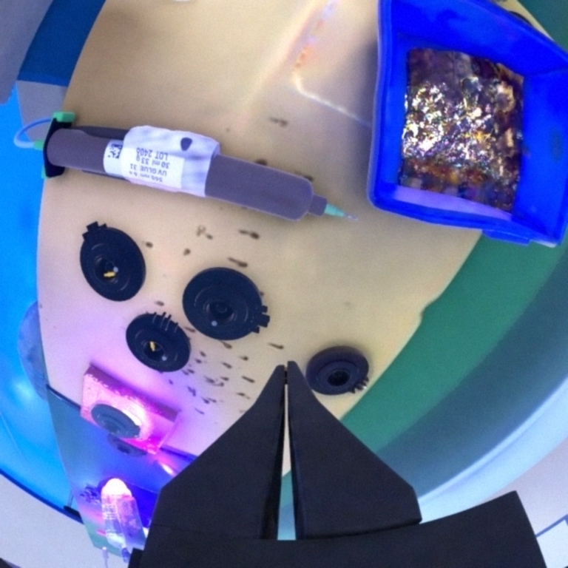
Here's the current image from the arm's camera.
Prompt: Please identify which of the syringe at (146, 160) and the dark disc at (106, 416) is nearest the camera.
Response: The syringe.

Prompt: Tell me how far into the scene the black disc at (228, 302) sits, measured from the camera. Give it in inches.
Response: 6.8 in.

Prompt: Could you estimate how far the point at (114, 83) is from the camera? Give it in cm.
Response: 11.9 cm.

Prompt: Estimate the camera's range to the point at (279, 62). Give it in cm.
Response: 12.0 cm.

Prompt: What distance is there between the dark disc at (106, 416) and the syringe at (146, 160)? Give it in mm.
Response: 243 mm.

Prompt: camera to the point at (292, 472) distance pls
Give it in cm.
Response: 8.0 cm.

